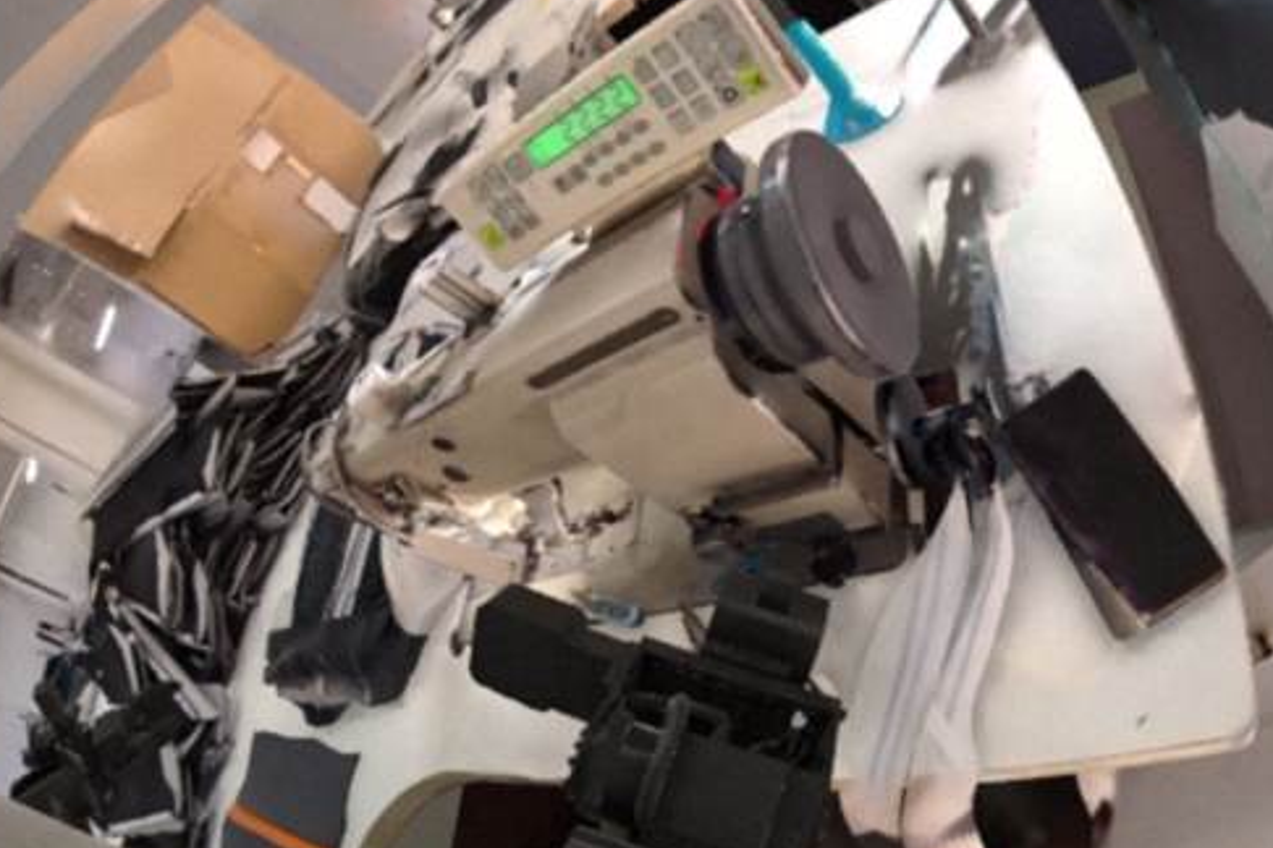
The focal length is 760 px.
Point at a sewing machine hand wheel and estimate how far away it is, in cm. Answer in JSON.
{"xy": [787, 270], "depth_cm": 32.4}
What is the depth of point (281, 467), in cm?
143.3
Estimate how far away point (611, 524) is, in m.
0.70
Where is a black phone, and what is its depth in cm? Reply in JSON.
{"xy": [1145, 519], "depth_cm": 36.6}
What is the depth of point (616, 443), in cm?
45.1
